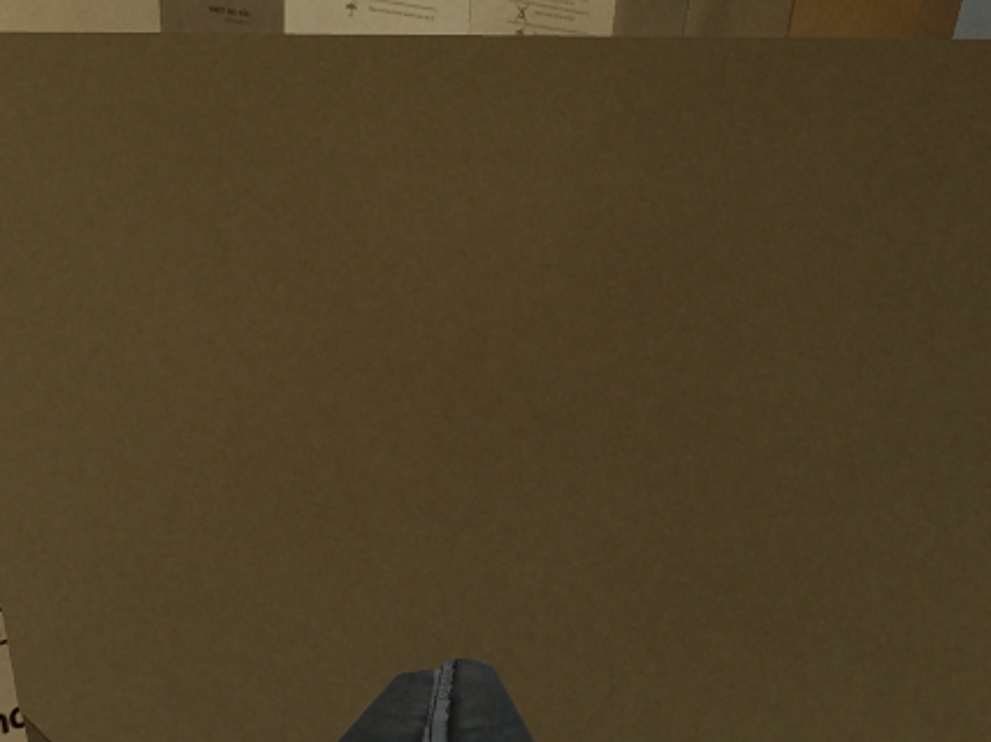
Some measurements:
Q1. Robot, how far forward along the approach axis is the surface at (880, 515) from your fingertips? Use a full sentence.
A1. The forward offset of the surface at (880, 515) from the gripper's fingertips along the approach axis is 0.013 metres.

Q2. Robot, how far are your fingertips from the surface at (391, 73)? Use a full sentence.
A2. Right now, the surface at (391, 73) is 0.084 metres from the gripper tips.

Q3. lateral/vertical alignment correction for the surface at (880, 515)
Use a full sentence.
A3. The lateral and vertical move bringing the gripper in line with the surface at (880, 515) is 0.047 metres to the right and 0.016 metres up.

